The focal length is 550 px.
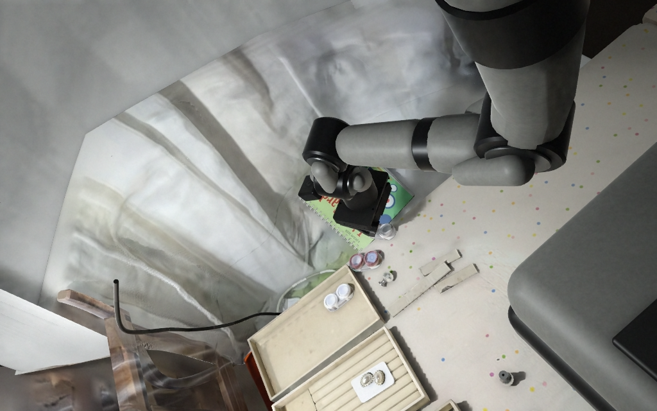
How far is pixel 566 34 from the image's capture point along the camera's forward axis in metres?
0.344

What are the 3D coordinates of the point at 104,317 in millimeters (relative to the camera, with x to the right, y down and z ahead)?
(-333, 166, 818)

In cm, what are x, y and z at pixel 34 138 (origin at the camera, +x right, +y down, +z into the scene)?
(-42.2, -9.6, 79.0)

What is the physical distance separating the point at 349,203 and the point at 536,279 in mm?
334

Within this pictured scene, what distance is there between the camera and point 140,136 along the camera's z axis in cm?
86.8

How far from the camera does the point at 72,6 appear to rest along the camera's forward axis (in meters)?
0.763

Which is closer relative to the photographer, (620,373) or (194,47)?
(620,373)

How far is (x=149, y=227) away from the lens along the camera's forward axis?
0.953 metres

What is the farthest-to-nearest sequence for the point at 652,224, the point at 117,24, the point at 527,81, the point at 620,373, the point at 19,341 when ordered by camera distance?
the point at 117,24 → the point at 19,341 → the point at 652,224 → the point at 620,373 → the point at 527,81

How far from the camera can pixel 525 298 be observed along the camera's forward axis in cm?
60.5

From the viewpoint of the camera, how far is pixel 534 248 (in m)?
0.832

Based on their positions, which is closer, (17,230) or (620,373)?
(620,373)

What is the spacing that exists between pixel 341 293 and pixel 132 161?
403 mm

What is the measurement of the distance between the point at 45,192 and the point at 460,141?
599 mm

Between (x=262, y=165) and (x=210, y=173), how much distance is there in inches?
4.71

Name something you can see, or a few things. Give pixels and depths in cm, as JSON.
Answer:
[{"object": "short beige divider", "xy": [456, 276], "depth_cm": 86.6}, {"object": "white earring card", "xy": [363, 385], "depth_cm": 82.7}, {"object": "beige ribbed tray", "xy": [335, 386], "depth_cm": 85.6}, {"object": "black cord", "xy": [116, 298], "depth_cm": 58.9}]

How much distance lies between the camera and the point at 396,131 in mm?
655

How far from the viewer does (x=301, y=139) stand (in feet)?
3.373
